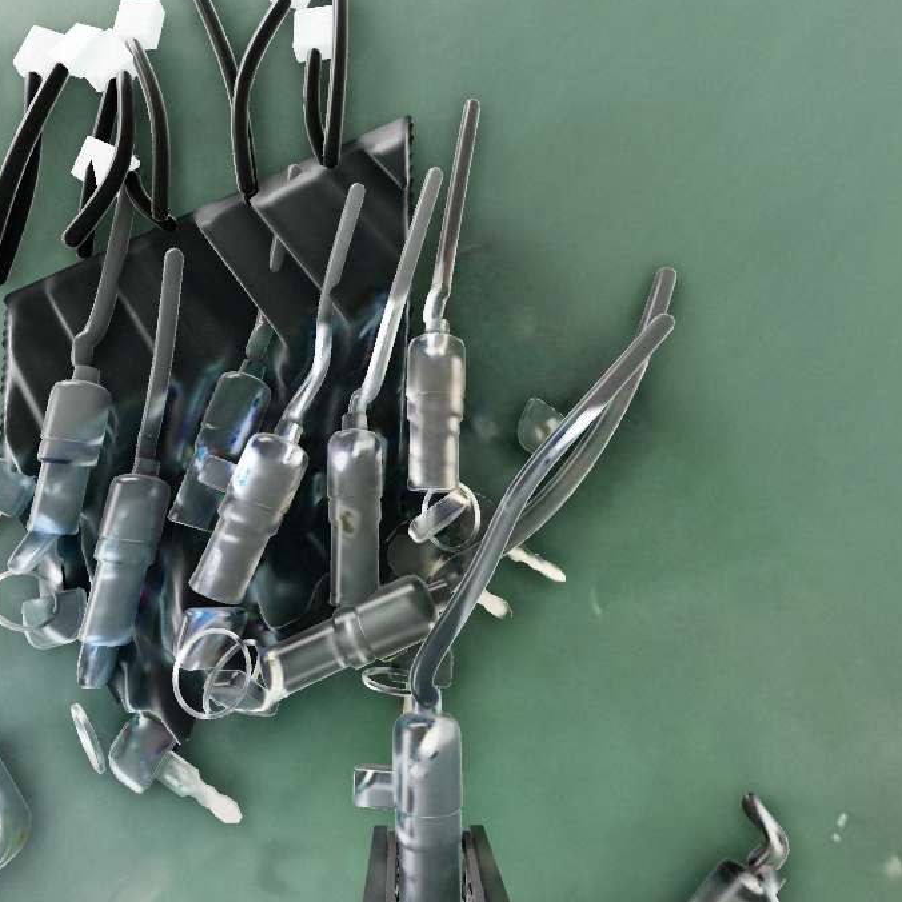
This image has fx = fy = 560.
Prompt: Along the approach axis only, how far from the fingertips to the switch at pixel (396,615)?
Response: 0.8 cm.

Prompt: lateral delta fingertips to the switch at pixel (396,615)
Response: Left by 0.9 cm.

